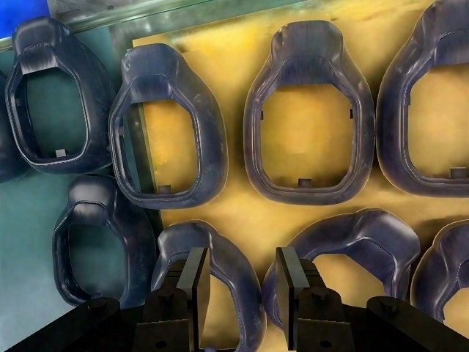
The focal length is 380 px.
Operator: Would you say the dark navy housing near (96, 95) is left or right of the gripper?
[1] right [2] left
Robot: 2
Operator: Need the left-right offset of the dark navy ring housing near (322, 44) wrt the fingertips.
[1] right by 49 millimetres [2] left by 49 millimetres
Robot: 1
Operator: how far till the fingertips are even with the dark navy ring housing near (322, 44)
[1] 108 millimetres [2] 58 millimetres
Robot: 1
Operator: Which horizontal and vertical shift centers the end effector on the surface at (349, 192)?
[1] right by 70 millimetres, then up by 10 millimetres [2] left by 70 millimetres, then up by 10 millimetres
Robot: 1
Operator: Need to align with the surface at (53, 21): what's my horizontal and vertical correction?
[1] right by 140 millimetres, then down by 126 millimetres [2] left by 140 millimetres, then up by 126 millimetres [3] left by 140 millimetres, then down by 126 millimetres [4] right by 140 millimetres, then up by 126 millimetres
Robot: 2
Operator: What advance is still needed to bring the fingertips level with the dark navy housing near (96, 95)?
[1] 149 millimetres [2] 367 millimetres [3] 234 millimetres
Robot: 1
